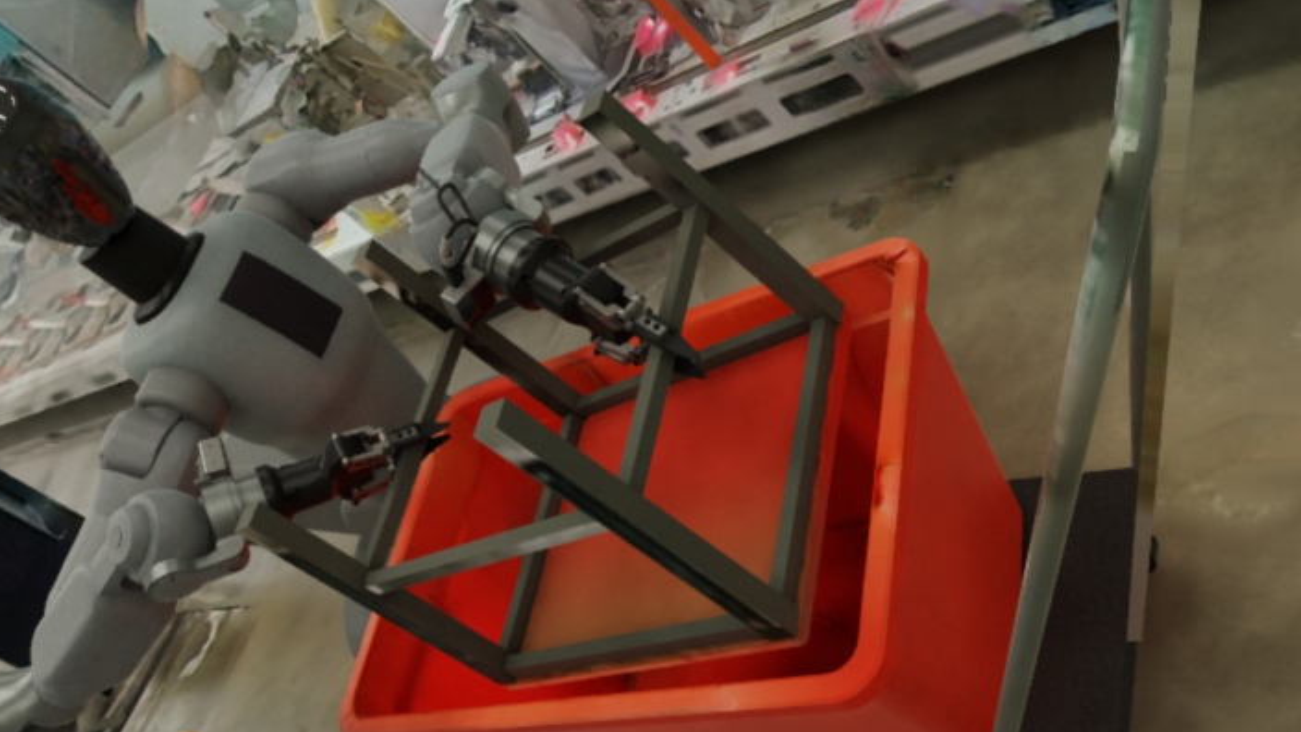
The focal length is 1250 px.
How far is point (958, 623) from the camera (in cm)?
113.7
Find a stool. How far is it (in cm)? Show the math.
Pixel: (688, 500)
Opposite edges: (457, 661), (726, 197)
Span in the image = sqrt((726 - 457)^2 + (661 - 197)^2) = 536 px
Actual span: about 52.1 cm
Depth = focal length * actual span / span in the image = 1250 * 52.1 / 536 = 121.5 cm
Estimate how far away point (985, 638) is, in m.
1.192
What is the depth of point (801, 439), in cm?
111.5
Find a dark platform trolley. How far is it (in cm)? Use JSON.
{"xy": [1045, 708], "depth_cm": 121.8}
